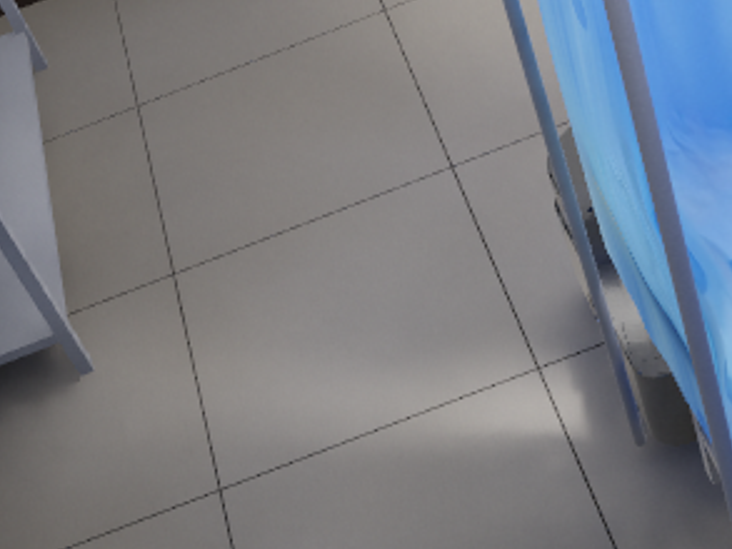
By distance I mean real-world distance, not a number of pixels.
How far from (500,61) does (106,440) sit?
122.0 centimetres

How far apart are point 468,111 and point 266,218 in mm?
500

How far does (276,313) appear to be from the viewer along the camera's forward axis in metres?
3.473

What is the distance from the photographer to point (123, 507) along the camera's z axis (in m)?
3.241

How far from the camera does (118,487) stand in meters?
3.278

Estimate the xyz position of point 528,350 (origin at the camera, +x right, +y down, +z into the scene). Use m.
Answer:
(0.304, 0.142, 3.214)

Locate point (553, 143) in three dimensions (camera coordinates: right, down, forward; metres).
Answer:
(0.272, -0.190, 2.481)

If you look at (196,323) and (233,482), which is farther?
(196,323)

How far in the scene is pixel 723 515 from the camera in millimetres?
2853

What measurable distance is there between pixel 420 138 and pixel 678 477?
3.574 feet

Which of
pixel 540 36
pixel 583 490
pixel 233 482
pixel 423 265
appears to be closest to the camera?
pixel 583 490

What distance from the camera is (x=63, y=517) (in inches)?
128.63

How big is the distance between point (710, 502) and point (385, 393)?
67.1 centimetres

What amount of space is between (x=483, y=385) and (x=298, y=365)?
0.390 meters

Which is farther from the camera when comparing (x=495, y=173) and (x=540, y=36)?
(x=540, y=36)

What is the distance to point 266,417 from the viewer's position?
129.53 inches

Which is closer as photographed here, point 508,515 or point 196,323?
point 508,515

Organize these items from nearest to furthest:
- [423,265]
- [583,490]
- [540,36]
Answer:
1. [583,490]
2. [423,265]
3. [540,36]

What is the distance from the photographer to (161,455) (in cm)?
330.3

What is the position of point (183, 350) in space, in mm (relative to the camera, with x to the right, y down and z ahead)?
(-369, 154, 3477)

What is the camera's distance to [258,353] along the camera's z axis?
11.194ft

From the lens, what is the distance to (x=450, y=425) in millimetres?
3147

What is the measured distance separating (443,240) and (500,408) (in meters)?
0.466
